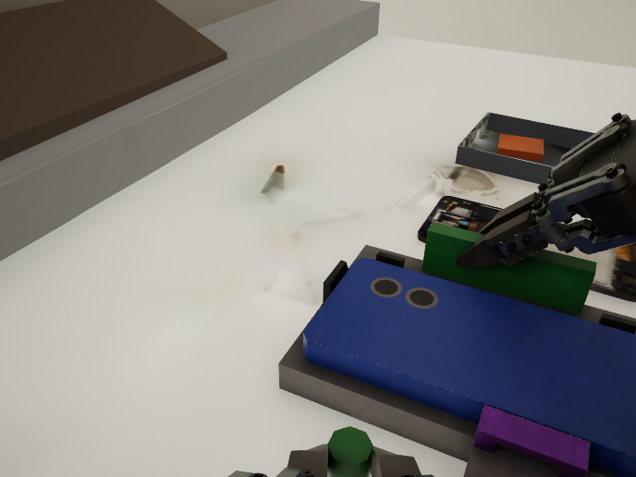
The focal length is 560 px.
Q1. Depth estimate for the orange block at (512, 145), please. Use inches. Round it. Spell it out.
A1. Twenty-two inches.

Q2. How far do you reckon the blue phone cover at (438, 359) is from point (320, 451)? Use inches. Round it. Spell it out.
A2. Four inches.

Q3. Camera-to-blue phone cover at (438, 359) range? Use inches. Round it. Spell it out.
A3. Eleven inches.

